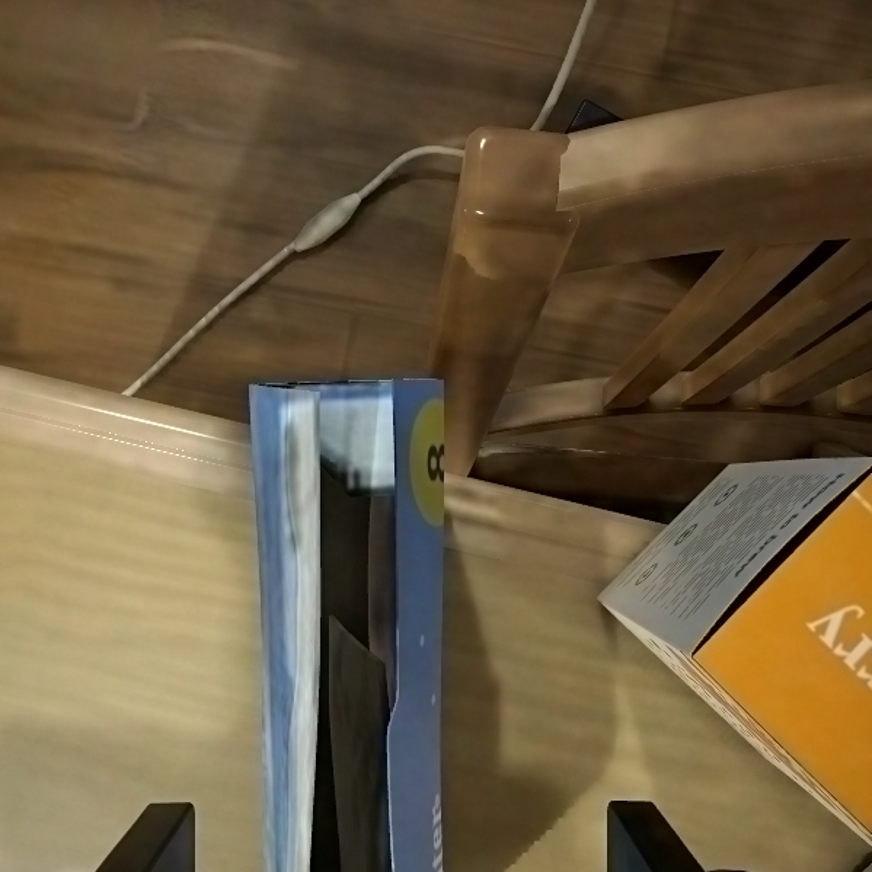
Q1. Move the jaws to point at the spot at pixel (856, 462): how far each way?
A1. right by 116 mm, up by 64 mm

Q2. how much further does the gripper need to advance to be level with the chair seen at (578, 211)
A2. approx. 124 mm

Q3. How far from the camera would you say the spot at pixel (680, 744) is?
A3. approx. 401 mm

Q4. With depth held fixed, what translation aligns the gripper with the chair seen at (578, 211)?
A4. right by 48 mm, up by 133 mm

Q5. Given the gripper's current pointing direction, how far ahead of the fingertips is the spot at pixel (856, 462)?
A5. approx. 103 mm

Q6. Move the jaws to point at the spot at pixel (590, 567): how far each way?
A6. right by 68 mm, up by 26 mm

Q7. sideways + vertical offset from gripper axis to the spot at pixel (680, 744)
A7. right by 101 mm, down by 39 mm

